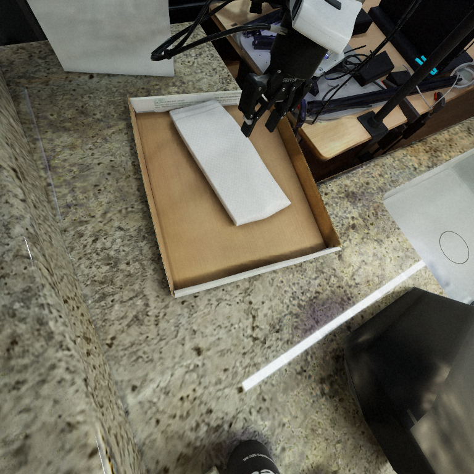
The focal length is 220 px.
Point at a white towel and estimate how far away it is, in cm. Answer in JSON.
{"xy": [221, 164], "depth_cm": 44.9}
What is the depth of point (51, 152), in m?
0.431
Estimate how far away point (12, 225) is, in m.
0.274
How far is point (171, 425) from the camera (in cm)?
33.6
